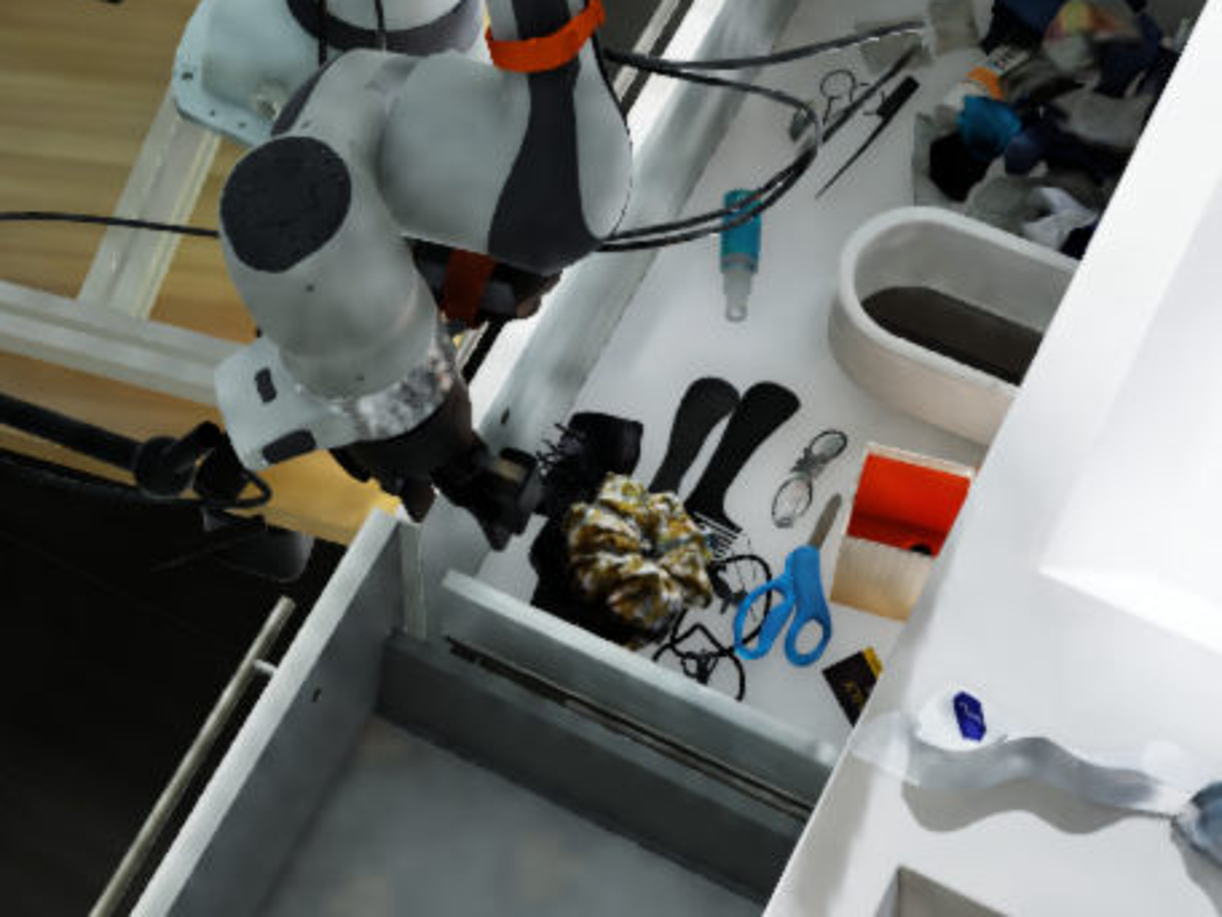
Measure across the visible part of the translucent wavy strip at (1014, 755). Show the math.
Real size ≈ 16.6 cm
Edges: (876, 718), (1184, 802)
Apparent size = √((1184 − 876)² + (802 − 718)²) = 319 px
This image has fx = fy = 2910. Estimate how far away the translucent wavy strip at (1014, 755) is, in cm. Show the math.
Depth = focal length × real size ÷ apparent size = 2910 × 16.6 ÷ 319 = 151.4 cm
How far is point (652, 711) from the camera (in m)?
1.85
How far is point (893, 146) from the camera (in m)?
2.10
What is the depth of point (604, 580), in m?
1.86
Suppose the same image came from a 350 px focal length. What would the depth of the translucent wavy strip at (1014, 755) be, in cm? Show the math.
Depth = focal length × real size ÷ apparent size = 350 × 16.6 ÷ 319 = 18.2 cm
